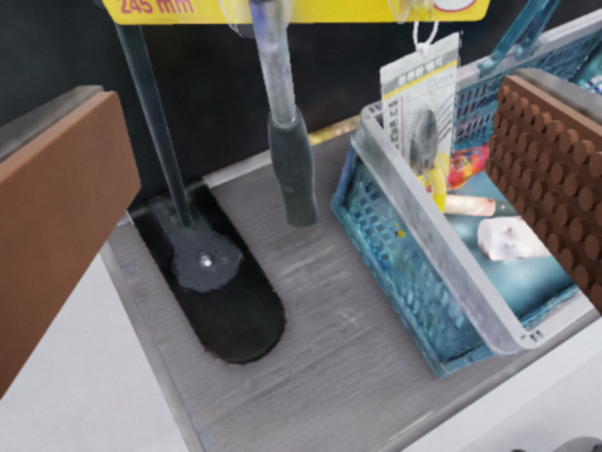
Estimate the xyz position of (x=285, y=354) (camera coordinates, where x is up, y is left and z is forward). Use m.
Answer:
(-0.115, 0.014, 0.407)

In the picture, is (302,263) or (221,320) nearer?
(221,320)

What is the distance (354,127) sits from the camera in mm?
512

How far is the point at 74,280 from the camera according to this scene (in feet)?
0.22

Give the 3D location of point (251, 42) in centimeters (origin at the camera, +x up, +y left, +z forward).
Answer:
(13.7, 3.7, 34.0)

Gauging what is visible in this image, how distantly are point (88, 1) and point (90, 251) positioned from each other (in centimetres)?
23.6

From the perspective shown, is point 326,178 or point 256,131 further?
point 326,178

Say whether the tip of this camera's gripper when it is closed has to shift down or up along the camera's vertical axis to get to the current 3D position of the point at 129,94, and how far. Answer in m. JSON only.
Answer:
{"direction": "up", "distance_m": 0.070}

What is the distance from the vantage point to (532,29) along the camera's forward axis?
1.178ft

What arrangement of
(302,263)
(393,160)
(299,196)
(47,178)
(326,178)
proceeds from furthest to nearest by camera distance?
1. (326,178)
2. (302,263)
3. (393,160)
4. (299,196)
5. (47,178)

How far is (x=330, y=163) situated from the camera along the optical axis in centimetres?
49.2

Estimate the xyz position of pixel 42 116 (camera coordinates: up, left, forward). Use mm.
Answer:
(17, 39, 70)

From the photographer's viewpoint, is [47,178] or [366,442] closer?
[47,178]

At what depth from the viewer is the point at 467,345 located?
34.8cm

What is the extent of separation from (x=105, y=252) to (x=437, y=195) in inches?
12.28

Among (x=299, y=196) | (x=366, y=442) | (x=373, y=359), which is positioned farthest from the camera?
(x=373, y=359)

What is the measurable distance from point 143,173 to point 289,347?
0.669 ft

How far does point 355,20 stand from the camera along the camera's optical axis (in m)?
0.17

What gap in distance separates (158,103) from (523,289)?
377mm

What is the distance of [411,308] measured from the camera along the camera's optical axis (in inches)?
16.13

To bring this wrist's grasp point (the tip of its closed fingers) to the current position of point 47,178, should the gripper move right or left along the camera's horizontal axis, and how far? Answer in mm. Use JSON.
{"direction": "left", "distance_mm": 35}

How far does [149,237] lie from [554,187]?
0.41 metres

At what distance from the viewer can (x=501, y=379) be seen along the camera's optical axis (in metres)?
0.41

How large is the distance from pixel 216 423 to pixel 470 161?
0.35m

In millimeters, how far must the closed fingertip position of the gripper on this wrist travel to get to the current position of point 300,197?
183

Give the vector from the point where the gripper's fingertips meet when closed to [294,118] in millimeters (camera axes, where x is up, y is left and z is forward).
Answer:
(26, 5, 111)

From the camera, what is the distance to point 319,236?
0.46 metres
